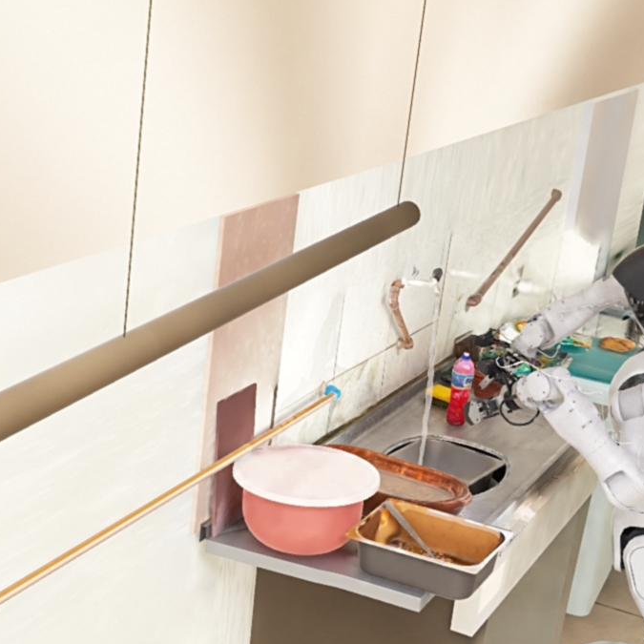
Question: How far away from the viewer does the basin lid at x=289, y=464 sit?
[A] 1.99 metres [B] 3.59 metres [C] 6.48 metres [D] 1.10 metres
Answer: B

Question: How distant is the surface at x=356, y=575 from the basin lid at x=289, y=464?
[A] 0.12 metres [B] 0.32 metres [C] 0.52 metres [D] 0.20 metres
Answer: B

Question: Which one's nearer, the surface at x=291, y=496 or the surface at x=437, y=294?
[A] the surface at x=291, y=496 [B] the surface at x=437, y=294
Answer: A

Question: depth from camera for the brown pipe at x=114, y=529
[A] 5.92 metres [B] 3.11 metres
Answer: B

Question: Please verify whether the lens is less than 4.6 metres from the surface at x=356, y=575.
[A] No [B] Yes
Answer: B

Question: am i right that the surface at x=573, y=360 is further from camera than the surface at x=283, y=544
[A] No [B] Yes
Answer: B

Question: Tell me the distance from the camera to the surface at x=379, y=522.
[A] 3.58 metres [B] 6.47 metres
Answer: A

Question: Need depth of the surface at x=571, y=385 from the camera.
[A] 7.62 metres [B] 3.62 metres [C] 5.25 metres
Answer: B

